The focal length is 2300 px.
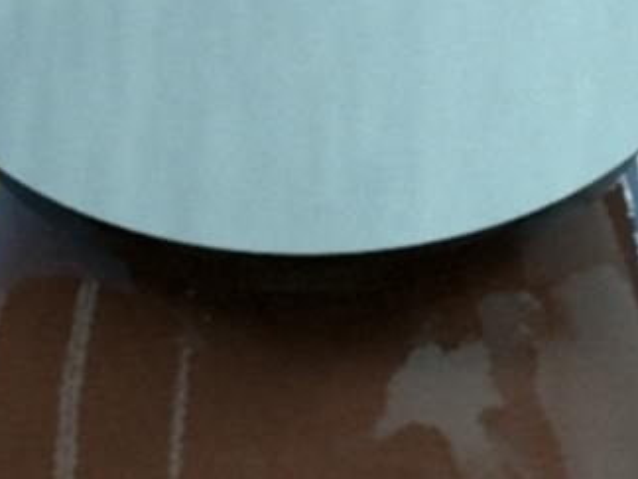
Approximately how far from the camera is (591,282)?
10.3 centimetres

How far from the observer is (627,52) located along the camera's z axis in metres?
0.089

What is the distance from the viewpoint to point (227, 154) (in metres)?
0.086

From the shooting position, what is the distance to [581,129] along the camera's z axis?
8.9 cm

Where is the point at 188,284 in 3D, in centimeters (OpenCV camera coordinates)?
(-0.5, 0.2, 9.6)

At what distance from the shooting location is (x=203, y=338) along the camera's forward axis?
3.84 inches

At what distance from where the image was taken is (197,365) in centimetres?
9.8

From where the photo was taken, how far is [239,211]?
88 mm

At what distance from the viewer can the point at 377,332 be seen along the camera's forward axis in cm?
9.7

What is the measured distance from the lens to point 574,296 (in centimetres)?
10.2
